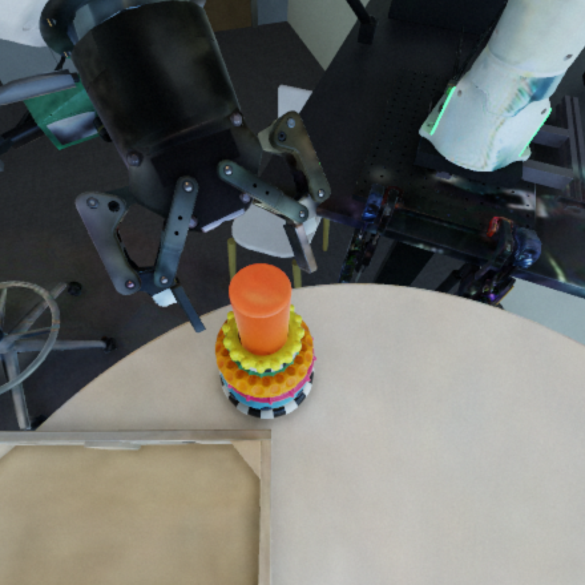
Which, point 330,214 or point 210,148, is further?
point 330,214

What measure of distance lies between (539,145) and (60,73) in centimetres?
84.0

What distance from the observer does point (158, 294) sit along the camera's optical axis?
19.4 centimetres

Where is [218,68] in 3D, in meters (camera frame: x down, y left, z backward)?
(-0.114, 0.038, -0.161)

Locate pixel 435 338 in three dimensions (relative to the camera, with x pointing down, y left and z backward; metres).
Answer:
(0.058, -0.175, -0.394)

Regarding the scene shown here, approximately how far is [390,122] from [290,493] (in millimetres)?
693

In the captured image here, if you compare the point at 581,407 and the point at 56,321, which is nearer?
the point at 581,407

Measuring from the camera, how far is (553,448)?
338mm

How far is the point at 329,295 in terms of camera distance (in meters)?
0.42

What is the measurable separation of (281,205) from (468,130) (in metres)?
0.46

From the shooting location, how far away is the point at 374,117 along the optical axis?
70.1 centimetres

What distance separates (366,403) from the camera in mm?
350

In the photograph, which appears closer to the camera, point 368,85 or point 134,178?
point 134,178

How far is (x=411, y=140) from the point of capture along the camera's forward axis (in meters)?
0.65

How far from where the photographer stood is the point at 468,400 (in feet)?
1.18

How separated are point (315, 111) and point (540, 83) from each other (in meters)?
0.40

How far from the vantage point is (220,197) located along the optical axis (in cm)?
19.3
